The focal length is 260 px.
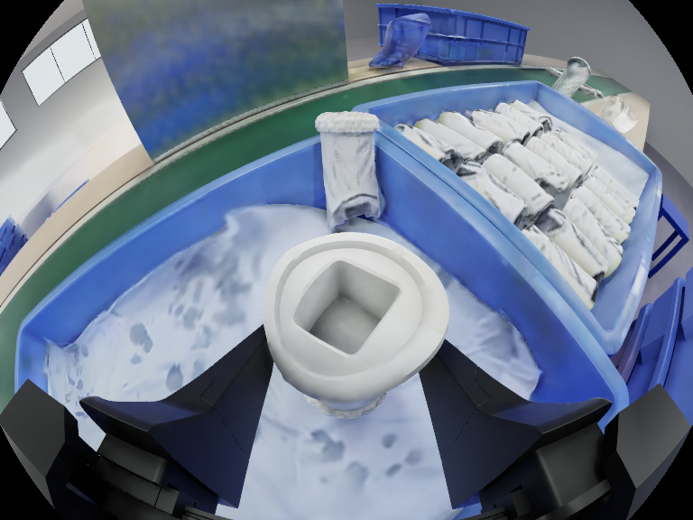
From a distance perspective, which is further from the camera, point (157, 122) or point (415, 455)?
point (157, 122)

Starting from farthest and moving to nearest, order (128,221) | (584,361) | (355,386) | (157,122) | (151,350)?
(157,122), (128,221), (151,350), (584,361), (355,386)

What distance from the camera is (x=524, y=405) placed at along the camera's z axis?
5.1 cm

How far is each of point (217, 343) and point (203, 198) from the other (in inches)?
6.04

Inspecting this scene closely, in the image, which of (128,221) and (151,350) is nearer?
(151,350)

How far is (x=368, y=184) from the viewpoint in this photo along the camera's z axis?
0.278 meters

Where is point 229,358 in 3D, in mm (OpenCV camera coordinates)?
(-39, 33, 78)

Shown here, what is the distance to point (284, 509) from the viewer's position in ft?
0.488

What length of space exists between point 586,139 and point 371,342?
76.8cm

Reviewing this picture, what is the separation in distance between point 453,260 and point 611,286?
0.219 m

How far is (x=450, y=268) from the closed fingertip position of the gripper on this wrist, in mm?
170

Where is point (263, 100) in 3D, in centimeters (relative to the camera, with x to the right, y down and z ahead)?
(-22.0, -42.1, 58.8)

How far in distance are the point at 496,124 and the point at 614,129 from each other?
38.4 cm

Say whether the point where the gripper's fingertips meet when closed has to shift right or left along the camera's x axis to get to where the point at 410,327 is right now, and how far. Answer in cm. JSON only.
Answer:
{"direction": "right", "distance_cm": 2.0}

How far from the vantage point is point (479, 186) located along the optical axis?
0.930 ft

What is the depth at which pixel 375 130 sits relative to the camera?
0.802ft

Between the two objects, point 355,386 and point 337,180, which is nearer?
point 355,386

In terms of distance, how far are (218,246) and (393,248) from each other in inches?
10.35

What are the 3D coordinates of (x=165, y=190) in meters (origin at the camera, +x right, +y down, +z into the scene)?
(-0.383, -0.146, 0.457)

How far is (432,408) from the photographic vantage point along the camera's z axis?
8.3 centimetres

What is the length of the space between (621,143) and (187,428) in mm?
819

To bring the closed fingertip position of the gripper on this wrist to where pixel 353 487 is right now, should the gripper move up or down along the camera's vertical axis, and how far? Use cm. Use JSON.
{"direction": "down", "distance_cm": 15.5}

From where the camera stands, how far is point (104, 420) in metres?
0.034

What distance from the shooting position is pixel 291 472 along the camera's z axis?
0.556 feet

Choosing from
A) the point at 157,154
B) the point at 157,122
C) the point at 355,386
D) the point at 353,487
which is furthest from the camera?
the point at 157,154

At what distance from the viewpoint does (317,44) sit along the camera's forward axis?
54.0 centimetres

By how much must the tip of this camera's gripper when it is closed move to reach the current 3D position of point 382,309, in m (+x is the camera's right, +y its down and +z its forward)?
(0.016, -0.013, -0.012)
